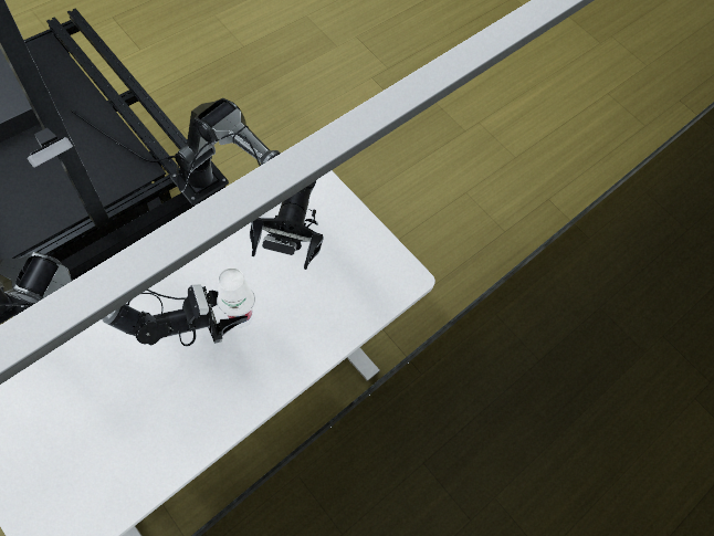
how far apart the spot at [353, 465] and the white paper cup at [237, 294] They're about 112 cm apart.
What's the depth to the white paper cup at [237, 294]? Around 148 cm.
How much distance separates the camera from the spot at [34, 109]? Looks like 141 cm.
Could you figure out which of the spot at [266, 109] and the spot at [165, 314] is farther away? The spot at [266, 109] is more distant.
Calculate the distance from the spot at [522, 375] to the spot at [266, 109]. That's roughly 162 cm.
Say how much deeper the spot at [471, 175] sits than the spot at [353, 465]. 61 cm farther.
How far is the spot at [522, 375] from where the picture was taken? Somewhere near 256 cm.
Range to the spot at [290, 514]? It's 227 cm away.
